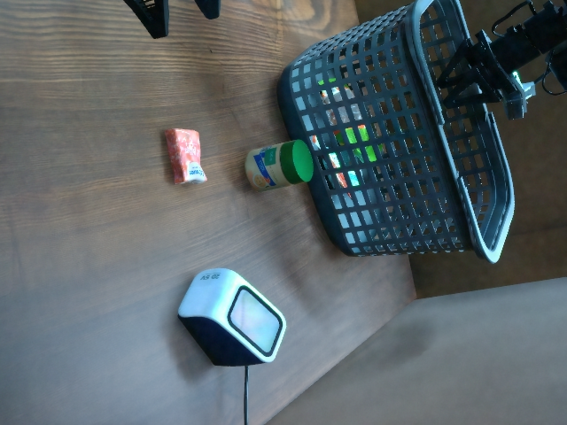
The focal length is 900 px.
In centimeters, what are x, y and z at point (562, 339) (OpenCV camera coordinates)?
(42.1, 19.2, 136.2)

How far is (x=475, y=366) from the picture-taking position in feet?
4.374

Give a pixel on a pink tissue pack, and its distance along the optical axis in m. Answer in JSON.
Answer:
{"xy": [185, 165], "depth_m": 1.187}

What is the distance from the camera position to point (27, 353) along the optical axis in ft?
2.997

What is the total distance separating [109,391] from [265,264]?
16.33 inches

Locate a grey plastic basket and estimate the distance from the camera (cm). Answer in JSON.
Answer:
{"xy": [296, 108], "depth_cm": 146.2}

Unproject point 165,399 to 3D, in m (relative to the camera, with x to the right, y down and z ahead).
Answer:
(-0.144, 0.228, 1.096)

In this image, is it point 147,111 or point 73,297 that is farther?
point 147,111

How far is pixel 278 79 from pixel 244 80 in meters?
0.093

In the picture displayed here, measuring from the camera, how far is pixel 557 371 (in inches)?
47.96

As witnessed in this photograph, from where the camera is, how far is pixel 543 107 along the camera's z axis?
1.771m

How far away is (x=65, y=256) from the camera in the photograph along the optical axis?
987mm

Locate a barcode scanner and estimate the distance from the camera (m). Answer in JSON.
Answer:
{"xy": [245, 330], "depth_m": 1.200}

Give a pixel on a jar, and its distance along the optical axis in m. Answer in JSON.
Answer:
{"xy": [267, 177], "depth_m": 1.346}

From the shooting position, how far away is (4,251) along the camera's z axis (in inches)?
35.88

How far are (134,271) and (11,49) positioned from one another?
295mm

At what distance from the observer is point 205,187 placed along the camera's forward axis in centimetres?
126.2

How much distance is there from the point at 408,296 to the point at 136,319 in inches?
35.65

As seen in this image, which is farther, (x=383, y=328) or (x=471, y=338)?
(x=383, y=328)

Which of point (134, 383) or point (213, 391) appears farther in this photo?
point (213, 391)

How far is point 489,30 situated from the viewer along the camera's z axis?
179.8cm
